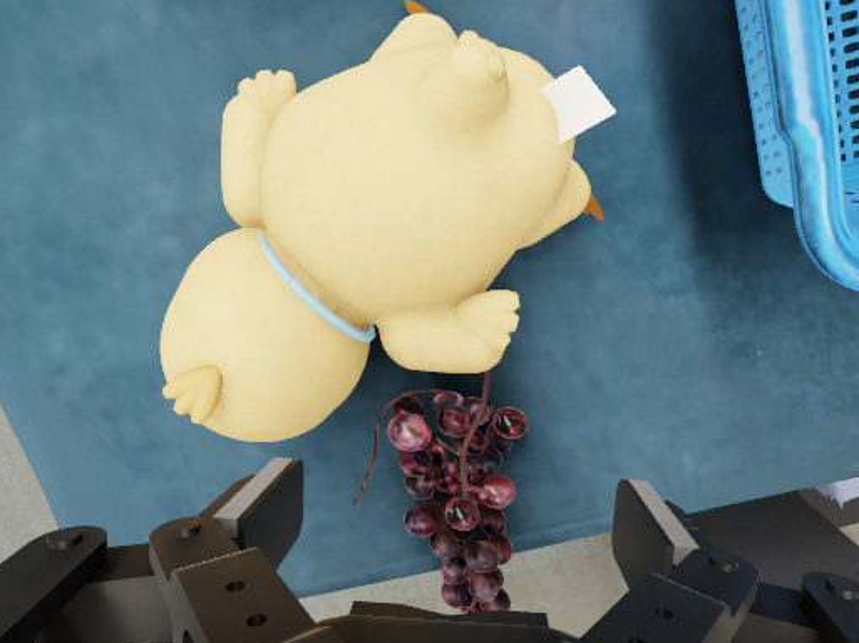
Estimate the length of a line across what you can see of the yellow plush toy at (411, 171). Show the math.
Actual size ≈ 17.6 cm
Edge pixels: (347, 396), (453, 30)
Size in the image = √((453 − 347)² + (396 − 30)²) = 381 px
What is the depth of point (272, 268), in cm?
22.3
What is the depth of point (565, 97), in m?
0.20
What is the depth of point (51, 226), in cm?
31.1
